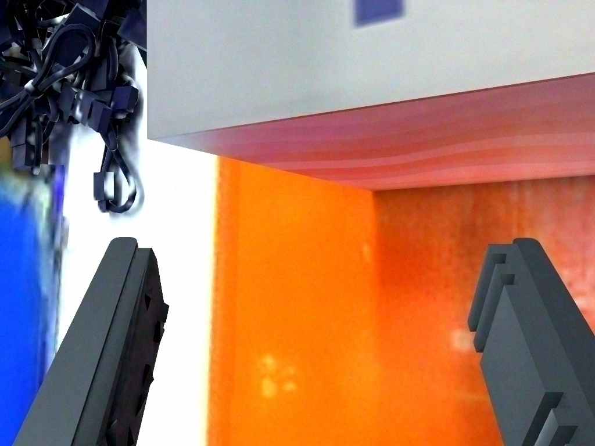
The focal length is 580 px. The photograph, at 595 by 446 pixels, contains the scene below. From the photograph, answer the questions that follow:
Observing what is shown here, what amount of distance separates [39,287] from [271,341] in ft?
0.507

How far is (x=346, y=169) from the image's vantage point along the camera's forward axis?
16.9cm

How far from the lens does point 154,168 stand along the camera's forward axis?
0.939 feet

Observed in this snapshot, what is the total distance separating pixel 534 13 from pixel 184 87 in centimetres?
6.6

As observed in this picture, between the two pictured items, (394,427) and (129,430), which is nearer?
(129,430)

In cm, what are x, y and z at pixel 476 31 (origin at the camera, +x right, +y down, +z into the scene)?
(2.7, -2.9, 8.9)

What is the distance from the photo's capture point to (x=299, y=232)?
0.797ft

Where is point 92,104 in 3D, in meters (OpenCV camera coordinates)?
(-0.097, -0.056, 0.276)

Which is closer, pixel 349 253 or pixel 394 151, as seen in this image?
pixel 394 151

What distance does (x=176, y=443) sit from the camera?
0.272 m

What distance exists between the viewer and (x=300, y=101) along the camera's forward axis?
0.104 meters

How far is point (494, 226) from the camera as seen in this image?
0.204 m

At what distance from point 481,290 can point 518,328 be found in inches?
0.56

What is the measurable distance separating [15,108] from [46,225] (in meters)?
0.066

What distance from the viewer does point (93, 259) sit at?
30.4cm

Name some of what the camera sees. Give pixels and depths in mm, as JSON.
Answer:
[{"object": "heaped black cable", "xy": [86, 20], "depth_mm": 271}]

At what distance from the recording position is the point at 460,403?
20.8cm

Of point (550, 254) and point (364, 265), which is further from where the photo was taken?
point (364, 265)
